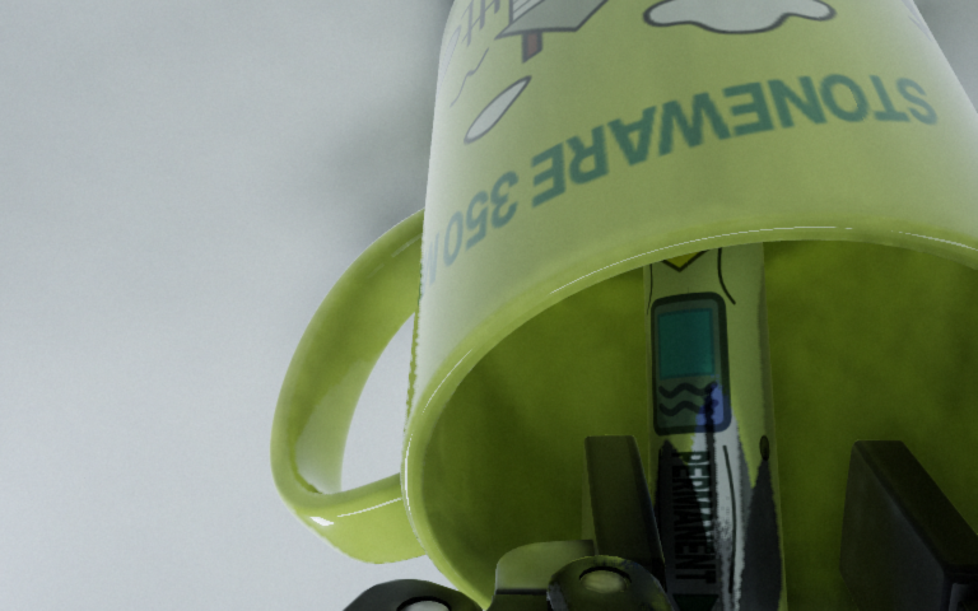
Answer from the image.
Is pixel x=149, y=119 on the gripper's right or left side?
=> left
What's the planar correction from the current tool axis to pixel x=302, y=189? [meters] A rough figure will do. Positive means right and down.
=> [-0.07, -0.03]
Seen from my wrist camera, is pixel x=149, y=119 above or below my line, and how far? [meters] A rough figure will do. Positive means down.
=> -0.04
